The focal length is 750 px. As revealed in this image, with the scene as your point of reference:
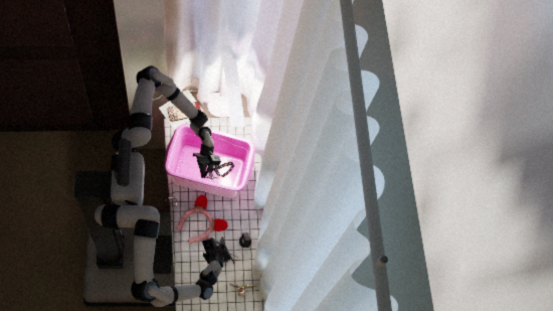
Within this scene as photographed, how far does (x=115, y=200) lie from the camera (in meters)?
2.802

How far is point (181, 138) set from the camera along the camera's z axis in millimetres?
3441

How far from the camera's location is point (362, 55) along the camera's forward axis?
6.109ft

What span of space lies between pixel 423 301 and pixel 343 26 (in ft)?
2.054

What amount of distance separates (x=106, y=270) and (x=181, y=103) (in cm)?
119.5

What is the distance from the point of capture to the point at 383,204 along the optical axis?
1.727 metres

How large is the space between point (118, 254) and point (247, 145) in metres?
0.877

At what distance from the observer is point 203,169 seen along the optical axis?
10.429 ft

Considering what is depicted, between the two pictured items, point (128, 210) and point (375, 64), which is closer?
point (375, 64)

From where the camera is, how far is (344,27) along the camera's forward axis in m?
1.683

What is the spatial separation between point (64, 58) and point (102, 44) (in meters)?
0.211

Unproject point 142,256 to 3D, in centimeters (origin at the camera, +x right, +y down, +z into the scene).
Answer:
(-48.6, 36.4, 272.4)

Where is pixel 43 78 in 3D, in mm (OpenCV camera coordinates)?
(-1137, -378, 3677)

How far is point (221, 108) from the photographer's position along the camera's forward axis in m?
3.618

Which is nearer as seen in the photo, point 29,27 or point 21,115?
point 29,27

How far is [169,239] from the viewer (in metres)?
3.905

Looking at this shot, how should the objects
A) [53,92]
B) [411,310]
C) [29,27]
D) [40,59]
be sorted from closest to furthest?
[411,310] < [29,27] < [40,59] < [53,92]
